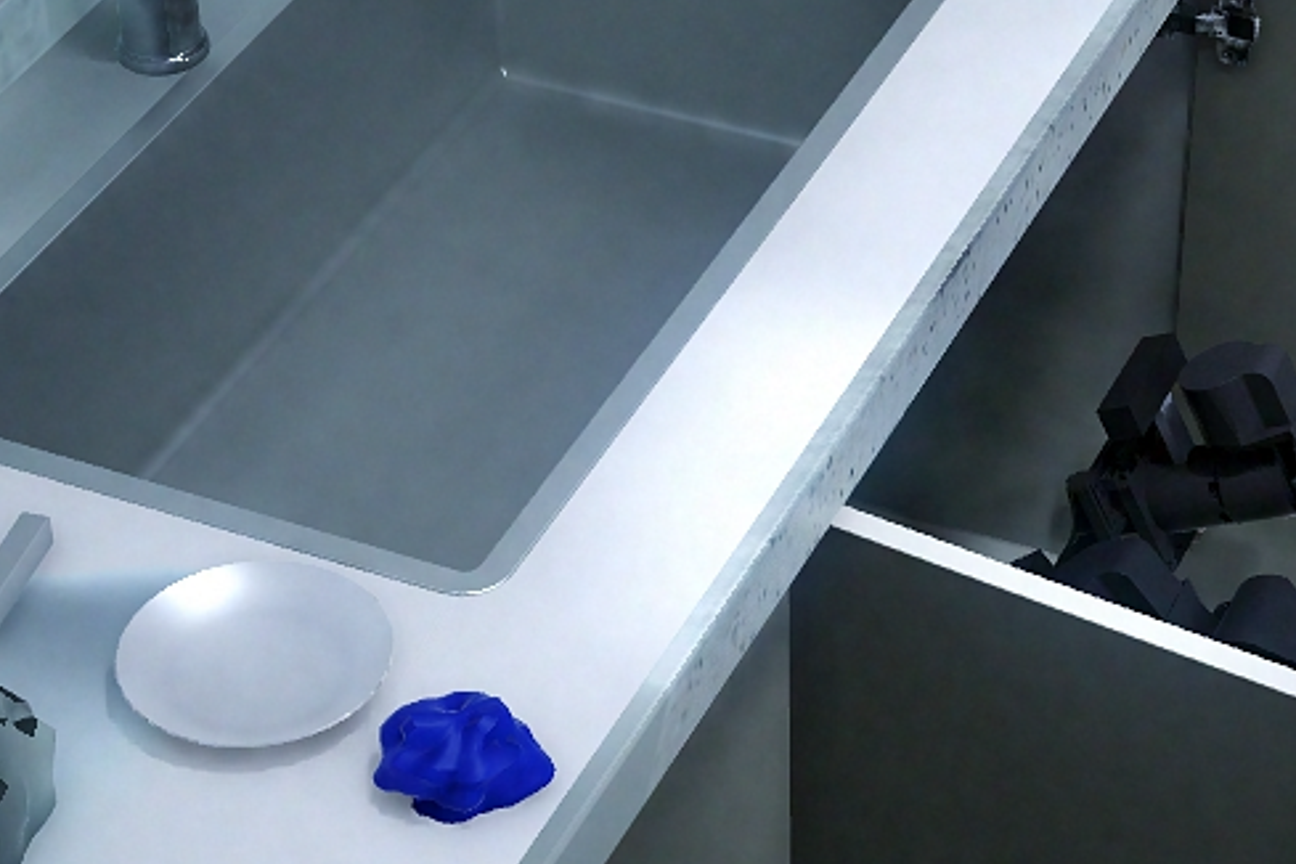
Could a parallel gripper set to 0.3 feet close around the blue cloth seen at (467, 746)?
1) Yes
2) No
1
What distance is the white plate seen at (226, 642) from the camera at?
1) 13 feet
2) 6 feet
2
